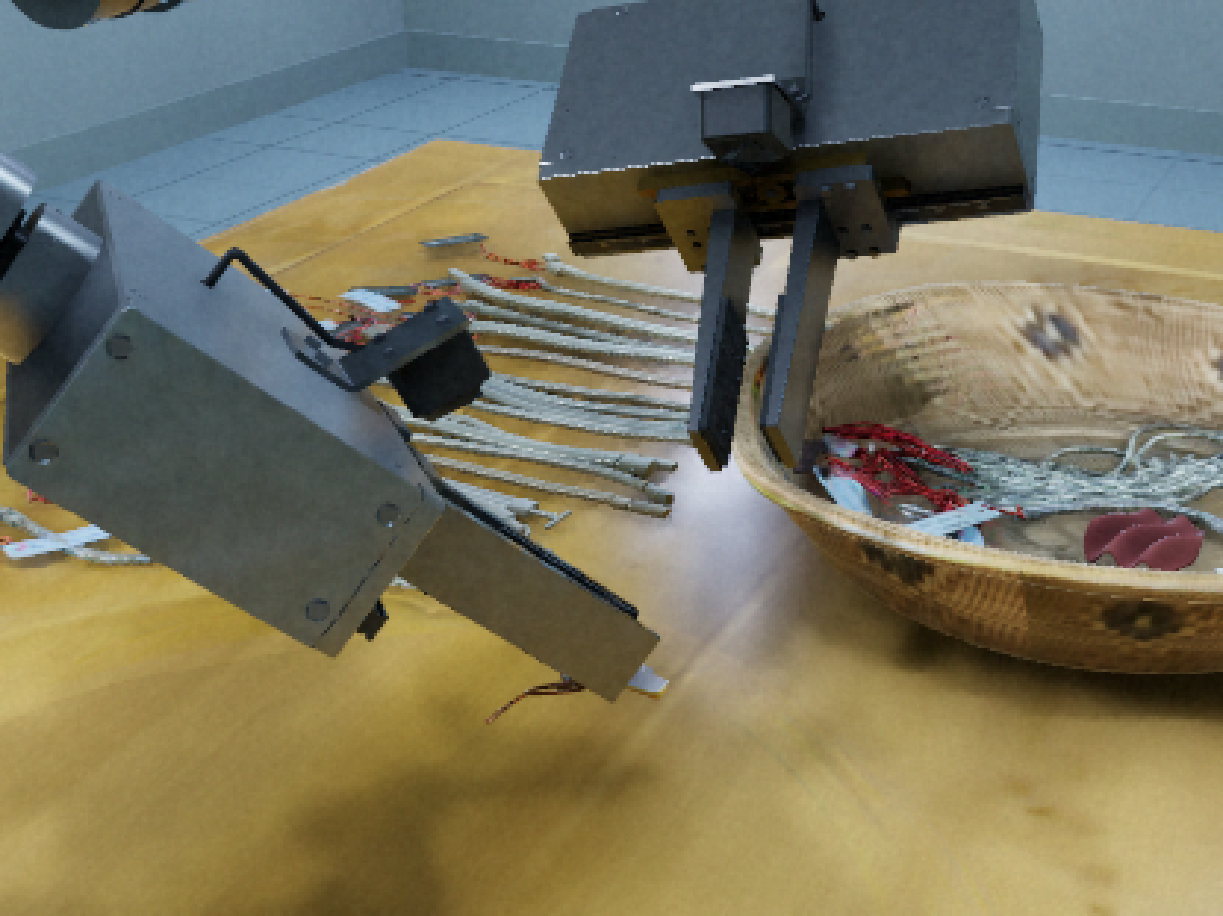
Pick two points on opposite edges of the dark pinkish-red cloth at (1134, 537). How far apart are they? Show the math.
True size ≈ 4.3 cm
Endpoints: (1085, 533), (1201, 543)
Size in pixels = √((1201 - 1085)² + (543 - 533)²) = 116 px
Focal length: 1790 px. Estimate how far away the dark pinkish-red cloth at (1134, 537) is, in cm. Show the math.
Depth = focal length · true size / size in pixels = 1790 · 4.3 / 116 = 66.4 cm
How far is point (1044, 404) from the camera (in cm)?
78.6
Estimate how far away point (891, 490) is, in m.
0.688
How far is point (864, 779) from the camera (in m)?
0.541
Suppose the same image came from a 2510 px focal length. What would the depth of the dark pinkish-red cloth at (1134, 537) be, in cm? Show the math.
Depth = focal length · true size / size in pixels = 2510 · 4.3 / 116 = 93.0 cm
